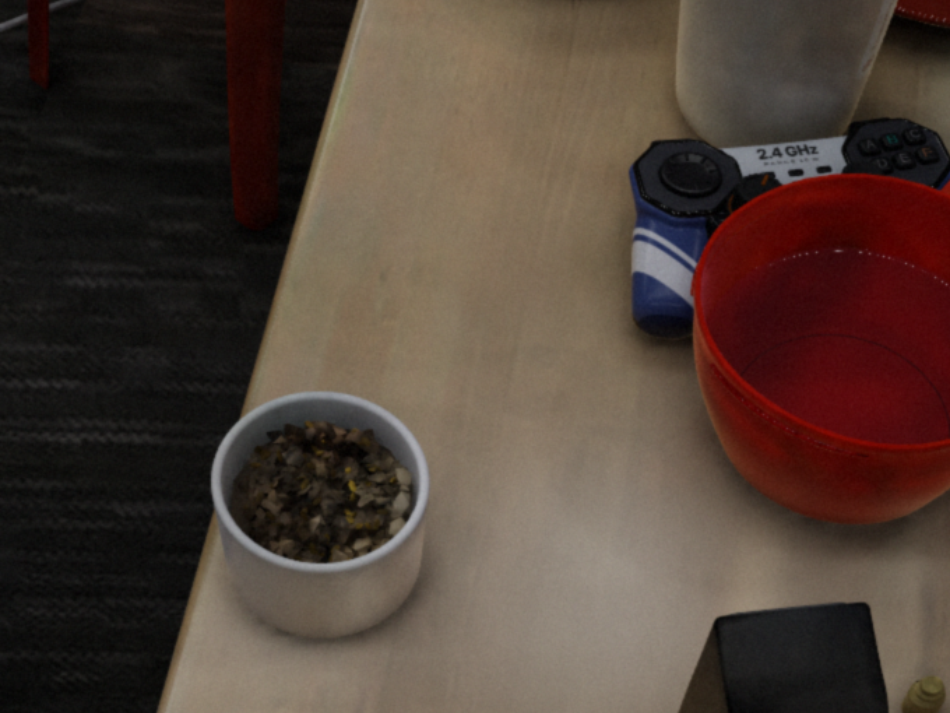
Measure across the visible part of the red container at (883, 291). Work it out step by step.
True size: about 14.2 cm
Edges: (826, 175), (921, 507)
Size in pixels = sqrt((921 - 826)^2 + (507 - 175)^2) = 345 px
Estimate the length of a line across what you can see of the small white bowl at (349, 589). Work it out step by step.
True size: about 9.3 cm
Edges: (320, 391), (320, 637)
Size in pixels = 637 - 391 = 246 px
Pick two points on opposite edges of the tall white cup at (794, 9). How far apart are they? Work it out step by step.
True size: about 9.1 cm
Edges: (680, 9), (893, 9)
Size in pixels = 893 - 680 = 213 px
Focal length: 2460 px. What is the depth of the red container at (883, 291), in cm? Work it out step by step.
Distance from the camera = focal length * true size / size in pixels = 2460 * 14.2 / 345 = 101.3 cm
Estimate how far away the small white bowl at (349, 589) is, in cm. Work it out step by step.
Distance from the camera = focal length * true size / size in pixels = 2460 * 9.3 / 246 = 93.0 cm
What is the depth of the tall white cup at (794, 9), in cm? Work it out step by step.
Distance from the camera = focal length * true size / size in pixels = 2460 * 9.1 / 213 = 105.1 cm
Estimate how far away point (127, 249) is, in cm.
226.6
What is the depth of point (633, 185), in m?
1.037
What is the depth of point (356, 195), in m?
1.070
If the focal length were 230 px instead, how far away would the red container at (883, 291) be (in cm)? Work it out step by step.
Distance from the camera = focal length * true size / size in pixels = 230 * 14.2 / 345 = 9.5 cm
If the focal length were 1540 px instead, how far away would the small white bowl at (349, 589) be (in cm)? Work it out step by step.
Distance from the camera = focal length * true size / size in pixels = 1540 * 9.3 / 246 = 58.2 cm
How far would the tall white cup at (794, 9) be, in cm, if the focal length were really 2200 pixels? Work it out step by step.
Distance from the camera = focal length * true size / size in pixels = 2200 * 9.1 / 213 = 94.0 cm
